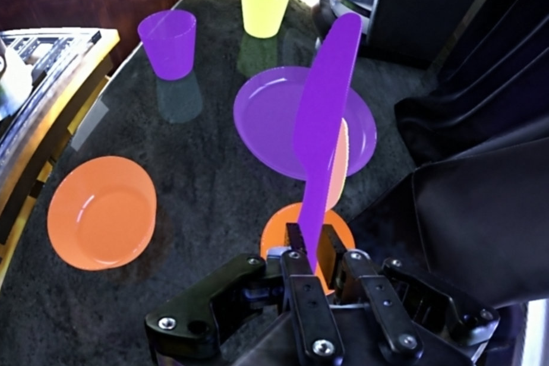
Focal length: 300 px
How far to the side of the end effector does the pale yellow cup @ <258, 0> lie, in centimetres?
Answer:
2.6 cm to the left.
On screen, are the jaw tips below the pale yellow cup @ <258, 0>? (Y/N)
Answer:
Y.
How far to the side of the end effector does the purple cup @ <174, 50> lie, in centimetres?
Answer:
13.2 cm to the left.
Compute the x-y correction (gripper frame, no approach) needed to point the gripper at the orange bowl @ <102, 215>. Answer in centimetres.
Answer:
20.0 cm to the left, then 3.8 cm down.
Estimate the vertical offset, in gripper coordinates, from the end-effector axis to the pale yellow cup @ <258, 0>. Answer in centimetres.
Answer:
23.6 cm up.
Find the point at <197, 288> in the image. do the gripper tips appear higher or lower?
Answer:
Higher.
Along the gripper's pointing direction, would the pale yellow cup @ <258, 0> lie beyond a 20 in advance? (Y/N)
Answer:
N.
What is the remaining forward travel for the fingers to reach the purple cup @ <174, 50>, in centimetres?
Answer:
22.3 cm.
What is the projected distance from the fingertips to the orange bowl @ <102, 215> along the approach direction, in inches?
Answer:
4.9 in.
